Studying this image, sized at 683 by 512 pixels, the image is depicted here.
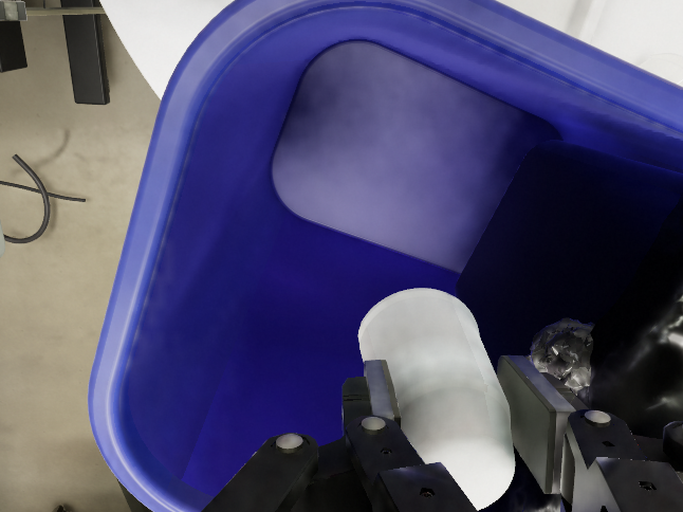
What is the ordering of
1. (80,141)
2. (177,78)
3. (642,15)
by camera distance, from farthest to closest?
1. (80,141)
2. (642,15)
3. (177,78)

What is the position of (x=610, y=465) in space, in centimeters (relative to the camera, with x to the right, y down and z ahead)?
(4.7, 3.7, 9.7)

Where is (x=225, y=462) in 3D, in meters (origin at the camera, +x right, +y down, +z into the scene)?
(-0.062, 0.111, 0.295)

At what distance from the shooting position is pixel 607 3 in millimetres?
523

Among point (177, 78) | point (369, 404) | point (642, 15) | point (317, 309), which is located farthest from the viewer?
point (642, 15)

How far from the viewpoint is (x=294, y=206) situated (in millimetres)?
595

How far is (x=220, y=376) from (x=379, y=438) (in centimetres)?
24.3

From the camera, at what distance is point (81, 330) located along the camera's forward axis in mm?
1512

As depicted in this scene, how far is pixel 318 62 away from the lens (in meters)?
0.535

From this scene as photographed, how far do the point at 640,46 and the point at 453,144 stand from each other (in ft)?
0.647

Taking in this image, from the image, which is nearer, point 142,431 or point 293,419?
point 142,431

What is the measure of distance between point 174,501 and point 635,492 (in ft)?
0.741

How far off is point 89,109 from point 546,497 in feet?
4.269

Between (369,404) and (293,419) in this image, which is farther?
(293,419)

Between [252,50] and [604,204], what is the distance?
0.225 metres

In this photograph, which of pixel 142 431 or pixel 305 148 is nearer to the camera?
pixel 142 431

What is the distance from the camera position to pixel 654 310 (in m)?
0.231

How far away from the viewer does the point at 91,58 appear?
3.688ft

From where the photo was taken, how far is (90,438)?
167.1 centimetres

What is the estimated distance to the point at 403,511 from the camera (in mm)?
86

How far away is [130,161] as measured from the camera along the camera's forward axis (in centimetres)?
131.9

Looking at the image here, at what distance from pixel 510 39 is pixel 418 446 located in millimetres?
129

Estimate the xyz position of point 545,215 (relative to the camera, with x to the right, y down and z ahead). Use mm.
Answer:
(142, -28, 386)
